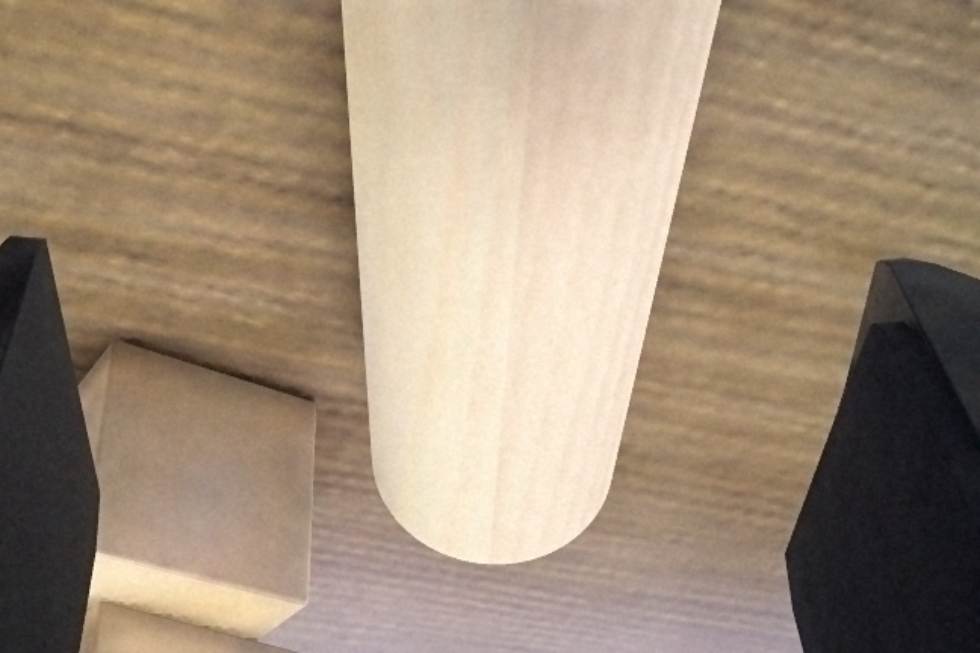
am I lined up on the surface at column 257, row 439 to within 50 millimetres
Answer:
no
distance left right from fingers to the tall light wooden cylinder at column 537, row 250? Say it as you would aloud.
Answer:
eight millimetres to the right
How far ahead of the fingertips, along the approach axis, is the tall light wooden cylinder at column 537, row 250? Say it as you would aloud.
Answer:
twenty-five millimetres
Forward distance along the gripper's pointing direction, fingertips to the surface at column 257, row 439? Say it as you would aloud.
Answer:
sixty-two millimetres
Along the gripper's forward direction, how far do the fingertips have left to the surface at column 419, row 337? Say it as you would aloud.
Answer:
thirty-two millimetres
